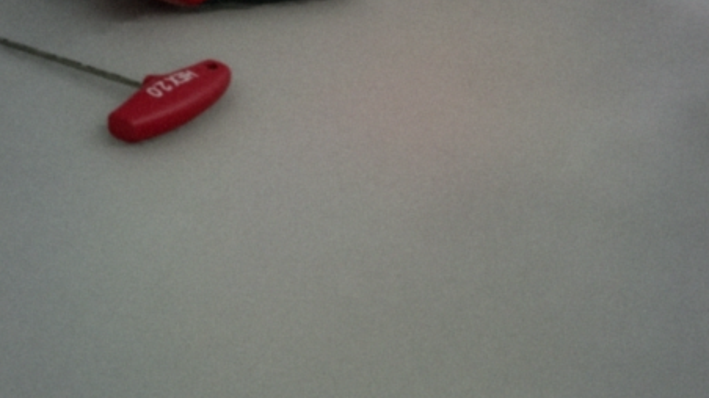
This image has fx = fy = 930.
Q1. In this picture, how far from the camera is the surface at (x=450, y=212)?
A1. Depth: 15.3 inches.

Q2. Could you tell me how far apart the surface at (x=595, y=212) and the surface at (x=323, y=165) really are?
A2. Estimated: 4.8 inches.

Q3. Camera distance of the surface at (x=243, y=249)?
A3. 13.3 inches, roughly.

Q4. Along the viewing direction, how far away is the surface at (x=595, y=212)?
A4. 16.2 inches or so.

